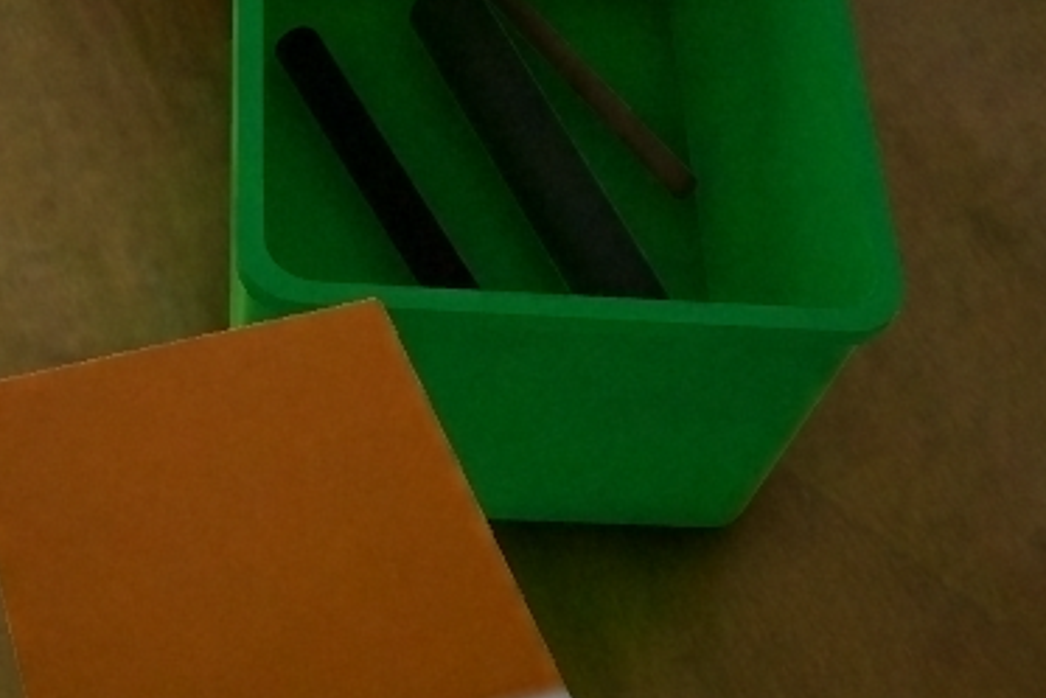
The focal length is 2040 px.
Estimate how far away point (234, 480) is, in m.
0.23
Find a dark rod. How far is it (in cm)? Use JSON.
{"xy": [433, 262], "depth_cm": 38.5}
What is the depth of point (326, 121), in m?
0.40
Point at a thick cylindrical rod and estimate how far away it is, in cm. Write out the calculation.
Pixel: (500, 77)
Edge pixels: (499, 174), (567, 131)
Span in pixels = sqrt((567 - 499)^2 + (174 - 131)^2) = 80 px
Physical span ≈ 1.6 cm
Distance = focal length * physical span / span in pixels = 2040 * 1.6 / 80 = 40.8 cm
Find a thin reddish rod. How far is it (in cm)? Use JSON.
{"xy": [680, 189], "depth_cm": 40.8}
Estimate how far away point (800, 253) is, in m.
0.35
